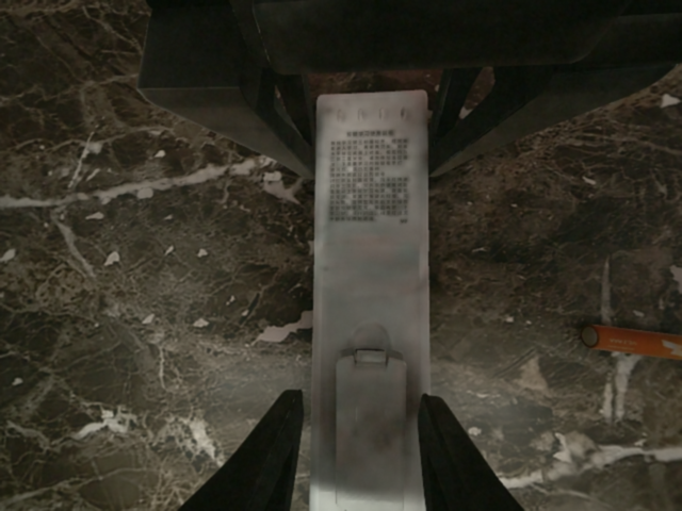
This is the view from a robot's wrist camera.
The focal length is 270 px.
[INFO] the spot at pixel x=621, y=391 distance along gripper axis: 31 millimetres.
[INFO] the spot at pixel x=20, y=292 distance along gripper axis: 41 millimetres.
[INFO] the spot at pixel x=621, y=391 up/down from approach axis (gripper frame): Down 18 millimetres.
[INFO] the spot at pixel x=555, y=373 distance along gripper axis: 33 millimetres.
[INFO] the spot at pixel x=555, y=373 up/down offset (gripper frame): Down 12 millimetres.
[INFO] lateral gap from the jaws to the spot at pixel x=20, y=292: Left 168 millimetres.
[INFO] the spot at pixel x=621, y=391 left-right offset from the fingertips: Right 117 millimetres.
